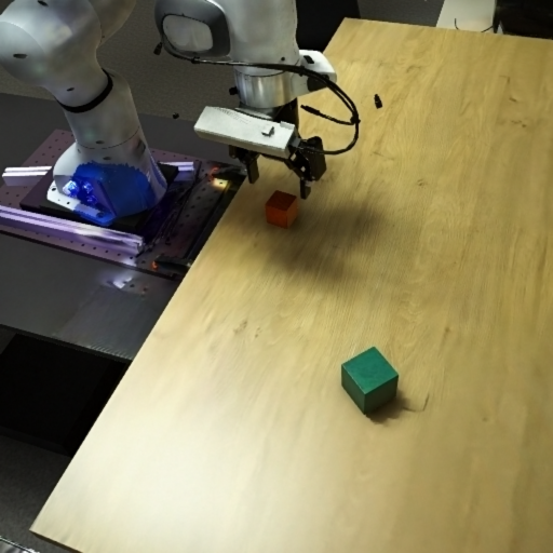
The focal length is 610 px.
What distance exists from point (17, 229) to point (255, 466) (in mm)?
693

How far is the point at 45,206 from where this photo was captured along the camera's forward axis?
1.109 metres

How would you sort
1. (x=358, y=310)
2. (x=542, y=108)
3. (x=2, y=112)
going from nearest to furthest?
(x=358, y=310) → (x=542, y=108) → (x=2, y=112)

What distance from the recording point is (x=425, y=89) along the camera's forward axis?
3.939 ft

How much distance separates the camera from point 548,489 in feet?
2.205

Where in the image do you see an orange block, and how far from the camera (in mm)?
[284, 207], 945 mm

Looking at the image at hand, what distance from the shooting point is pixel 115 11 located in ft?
2.889

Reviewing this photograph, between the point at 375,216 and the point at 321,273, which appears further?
the point at 375,216

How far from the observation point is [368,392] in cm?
71.1

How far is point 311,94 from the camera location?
1.218 m

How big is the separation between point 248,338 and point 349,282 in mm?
173

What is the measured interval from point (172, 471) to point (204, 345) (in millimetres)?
181

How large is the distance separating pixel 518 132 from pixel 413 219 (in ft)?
0.996

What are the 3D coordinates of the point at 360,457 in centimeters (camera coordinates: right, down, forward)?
(9.9, 21.3, 71.3)

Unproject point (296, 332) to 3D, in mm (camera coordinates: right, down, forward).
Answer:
(28, 77, 838)

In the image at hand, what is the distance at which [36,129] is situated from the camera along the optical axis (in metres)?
1.367

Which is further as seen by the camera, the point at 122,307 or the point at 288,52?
the point at 122,307

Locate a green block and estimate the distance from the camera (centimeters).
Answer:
[367, 393], 71.1 centimeters

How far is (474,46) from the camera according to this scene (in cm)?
129.0
